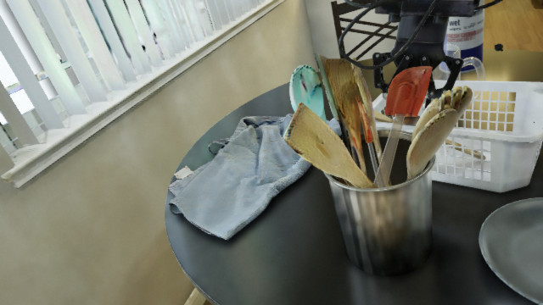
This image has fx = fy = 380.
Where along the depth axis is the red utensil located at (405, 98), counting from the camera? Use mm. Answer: The camera is 549 mm from the red utensil located at (405, 98).
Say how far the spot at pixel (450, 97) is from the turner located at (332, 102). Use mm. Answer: That's roughly 182 mm.
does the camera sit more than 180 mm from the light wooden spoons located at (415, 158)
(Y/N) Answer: Y
